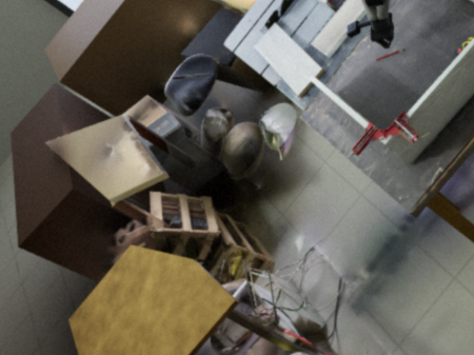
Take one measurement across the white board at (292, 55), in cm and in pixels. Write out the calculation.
Physical span ≈ 13.0 cm
Endpoints: (277, 72), (301, 47)
Span in the image = √((301 − 277)² + (72 − 47)²) = 35 px
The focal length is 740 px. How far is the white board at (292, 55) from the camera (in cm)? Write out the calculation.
Distance = focal length × physical span ÷ span in the image = 740 × 13.0 ÷ 35 = 274.9 cm
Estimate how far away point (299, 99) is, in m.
2.645
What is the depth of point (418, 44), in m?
2.362
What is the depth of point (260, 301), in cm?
310.1
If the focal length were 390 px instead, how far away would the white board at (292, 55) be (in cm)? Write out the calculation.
Distance = focal length × physical span ÷ span in the image = 390 × 13.0 ÷ 35 = 144.9 cm
